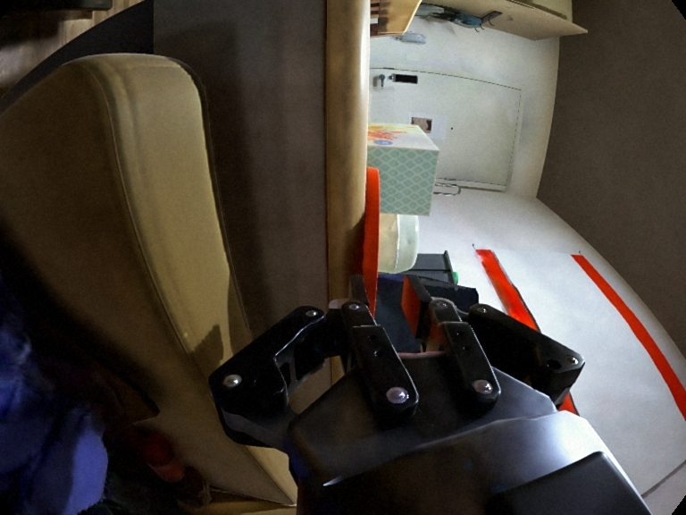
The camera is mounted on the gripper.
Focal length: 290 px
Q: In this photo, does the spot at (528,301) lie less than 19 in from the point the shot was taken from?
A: No
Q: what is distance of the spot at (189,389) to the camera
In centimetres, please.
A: That's 13.8 cm.
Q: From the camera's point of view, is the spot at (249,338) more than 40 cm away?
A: No
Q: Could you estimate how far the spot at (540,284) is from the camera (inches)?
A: Close to 49.0 in.
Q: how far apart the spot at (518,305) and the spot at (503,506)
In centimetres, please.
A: About 136.9 cm, straight-line.
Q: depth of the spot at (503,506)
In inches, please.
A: 0.8 in, roughly.
